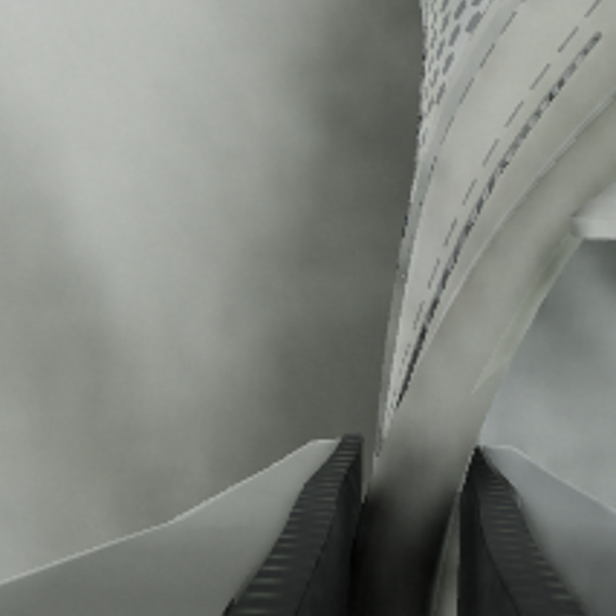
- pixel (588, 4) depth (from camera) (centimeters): 8
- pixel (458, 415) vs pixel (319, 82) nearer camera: pixel (458, 415)
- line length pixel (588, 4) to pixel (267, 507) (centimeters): 4
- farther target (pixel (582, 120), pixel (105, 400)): pixel (105, 400)
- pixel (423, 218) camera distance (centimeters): 9
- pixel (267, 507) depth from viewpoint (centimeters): 7
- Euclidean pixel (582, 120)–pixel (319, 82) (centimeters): 9
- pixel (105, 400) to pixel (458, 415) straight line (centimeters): 9
